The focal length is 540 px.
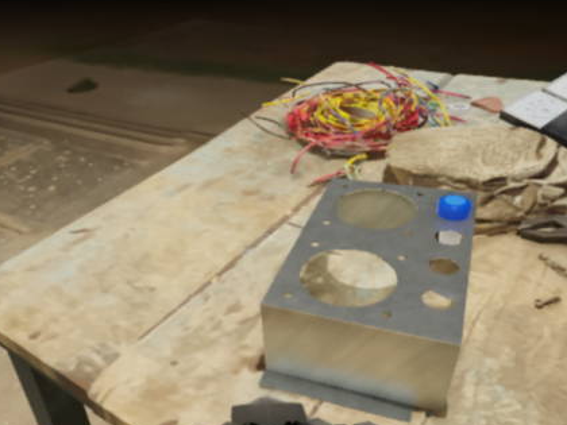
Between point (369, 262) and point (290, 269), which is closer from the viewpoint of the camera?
point (290, 269)

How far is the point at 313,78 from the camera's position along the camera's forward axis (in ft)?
3.44

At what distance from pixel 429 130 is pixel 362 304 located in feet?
0.98

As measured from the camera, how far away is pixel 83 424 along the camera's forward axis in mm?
585

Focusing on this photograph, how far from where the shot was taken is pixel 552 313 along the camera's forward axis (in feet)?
1.53

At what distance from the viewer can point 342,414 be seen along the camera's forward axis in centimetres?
38.0

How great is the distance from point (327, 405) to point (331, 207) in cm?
18.5

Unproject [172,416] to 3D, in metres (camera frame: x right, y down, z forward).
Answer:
(-0.080, 0.147, 0.380)

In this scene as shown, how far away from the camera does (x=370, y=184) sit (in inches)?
21.28

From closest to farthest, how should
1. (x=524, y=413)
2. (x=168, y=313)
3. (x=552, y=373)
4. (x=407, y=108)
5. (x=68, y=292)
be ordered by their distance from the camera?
(x=524, y=413)
(x=552, y=373)
(x=168, y=313)
(x=68, y=292)
(x=407, y=108)

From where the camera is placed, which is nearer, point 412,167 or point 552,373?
point 552,373

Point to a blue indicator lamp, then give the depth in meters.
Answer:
[450,208], 0.474 meters

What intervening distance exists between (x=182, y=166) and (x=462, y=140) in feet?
1.16

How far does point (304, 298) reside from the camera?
15.48 inches

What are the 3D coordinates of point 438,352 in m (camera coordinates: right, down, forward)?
(0.098, 0.090, 0.359)

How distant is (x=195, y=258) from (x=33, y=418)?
979 millimetres

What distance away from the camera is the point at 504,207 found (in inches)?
22.87

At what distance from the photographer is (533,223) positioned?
0.56 meters
